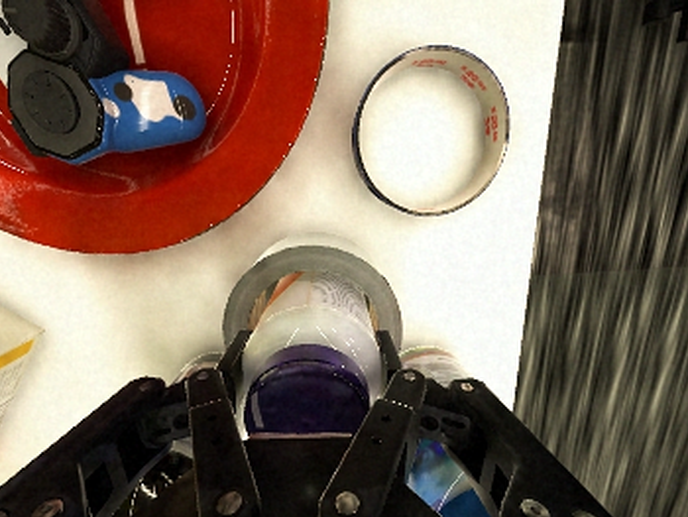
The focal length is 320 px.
Q1. lateral offset of the blue tape roll seen at [472, 73] from the gripper fingers? Round it.
A1. Around 9 centimeters to the right.

Q2. I need the approach-axis distance from the fingertips to the blue tape roll seen at [472, 73]. Round it.
A2. 5 centimeters ahead.

